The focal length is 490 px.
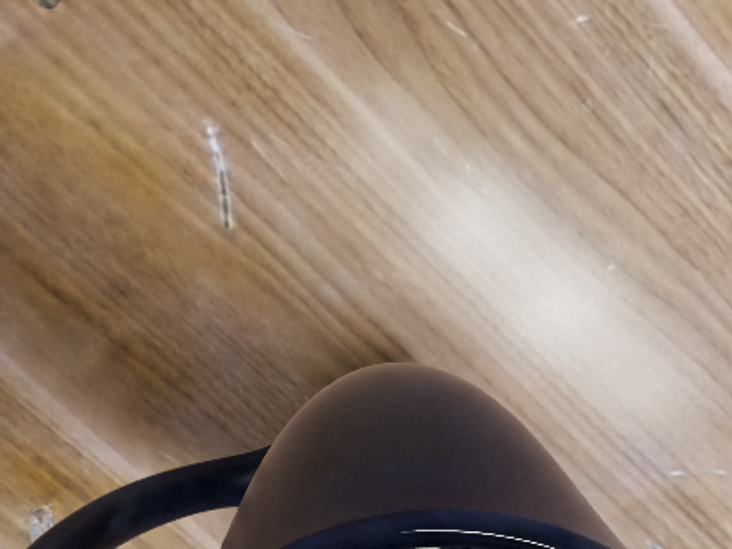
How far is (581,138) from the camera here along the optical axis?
0.19 m

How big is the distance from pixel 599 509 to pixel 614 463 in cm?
2.2

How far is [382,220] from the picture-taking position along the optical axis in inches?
7.69

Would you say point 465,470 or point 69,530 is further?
point 69,530

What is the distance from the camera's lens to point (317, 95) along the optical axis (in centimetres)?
19.4

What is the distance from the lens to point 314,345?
0.20 m

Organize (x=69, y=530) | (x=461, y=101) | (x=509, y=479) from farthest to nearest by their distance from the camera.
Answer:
(x=461, y=101), (x=69, y=530), (x=509, y=479)

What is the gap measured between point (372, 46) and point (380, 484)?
0.17 meters

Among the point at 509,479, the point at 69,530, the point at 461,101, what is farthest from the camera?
the point at 461,101

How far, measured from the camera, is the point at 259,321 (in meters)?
0.20

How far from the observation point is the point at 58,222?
0.649ft

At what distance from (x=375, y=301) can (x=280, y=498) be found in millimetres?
129

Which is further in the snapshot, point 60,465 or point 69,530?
point 60,465

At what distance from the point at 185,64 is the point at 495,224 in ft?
0.44

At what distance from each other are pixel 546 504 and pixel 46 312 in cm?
20.8

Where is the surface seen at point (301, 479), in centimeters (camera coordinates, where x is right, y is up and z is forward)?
(-1.0, -3.3, 7.4)

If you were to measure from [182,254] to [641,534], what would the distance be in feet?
0.75

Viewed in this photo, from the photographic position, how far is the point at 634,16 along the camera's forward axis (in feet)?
0.62

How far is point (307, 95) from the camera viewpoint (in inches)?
7.63

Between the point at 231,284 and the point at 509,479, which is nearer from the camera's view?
the point at 509,479

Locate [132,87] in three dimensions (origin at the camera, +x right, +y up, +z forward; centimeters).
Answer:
(-8.9, 7.0, 19.5)

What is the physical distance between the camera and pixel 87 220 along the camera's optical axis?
7.78 inches

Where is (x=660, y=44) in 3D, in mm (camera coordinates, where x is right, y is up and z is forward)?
(110, 85, 190)
